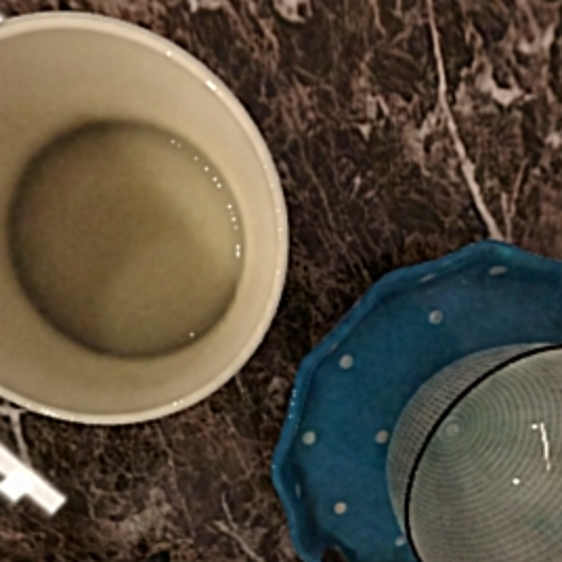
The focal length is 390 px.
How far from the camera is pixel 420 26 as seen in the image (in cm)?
20.4

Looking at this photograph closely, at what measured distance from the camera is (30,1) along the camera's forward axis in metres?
0.159

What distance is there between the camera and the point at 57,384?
0.336 feet

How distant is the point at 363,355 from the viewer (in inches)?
7.57

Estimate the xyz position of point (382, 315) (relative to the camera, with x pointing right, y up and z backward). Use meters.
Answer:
(0.047, -0.023, -0.194)

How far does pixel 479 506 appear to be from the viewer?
7.39 inches

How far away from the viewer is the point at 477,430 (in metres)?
0.202

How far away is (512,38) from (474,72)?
22 mm

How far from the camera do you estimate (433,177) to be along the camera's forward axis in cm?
21.1

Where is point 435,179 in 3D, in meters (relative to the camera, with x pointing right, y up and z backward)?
(0.071, 0.040, -0.211)

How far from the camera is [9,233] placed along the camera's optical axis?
0.488ft

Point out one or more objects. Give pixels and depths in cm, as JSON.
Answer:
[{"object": "light green bowl", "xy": [472, 508], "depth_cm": 18.7}, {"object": "cream mug", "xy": [17, 175], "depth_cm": 14.8}]
